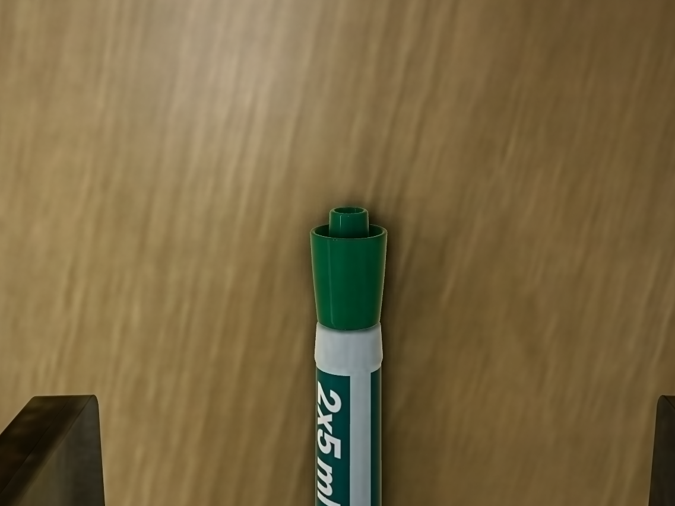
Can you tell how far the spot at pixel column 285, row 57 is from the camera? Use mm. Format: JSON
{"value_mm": 211}
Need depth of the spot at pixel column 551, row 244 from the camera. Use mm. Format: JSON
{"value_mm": 223}
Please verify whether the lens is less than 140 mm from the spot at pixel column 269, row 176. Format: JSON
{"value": false}
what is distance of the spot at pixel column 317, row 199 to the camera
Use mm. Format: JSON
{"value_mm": 220}
